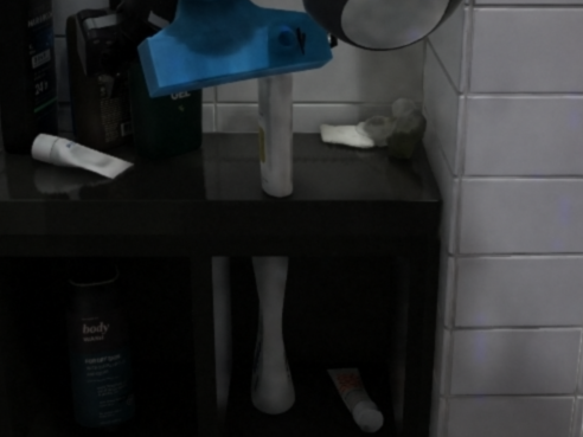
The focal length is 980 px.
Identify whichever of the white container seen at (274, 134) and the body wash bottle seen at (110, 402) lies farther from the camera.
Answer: the body wash bottle
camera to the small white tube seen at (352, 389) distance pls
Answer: 108.7 cm
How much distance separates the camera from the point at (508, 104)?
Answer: 82.5 cm
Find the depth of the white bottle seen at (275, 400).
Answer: 106.6 cm
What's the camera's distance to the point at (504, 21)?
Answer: 79.7 cm
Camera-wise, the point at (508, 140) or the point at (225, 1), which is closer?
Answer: the point at (225, 1)
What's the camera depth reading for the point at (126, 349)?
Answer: 102.8 cm
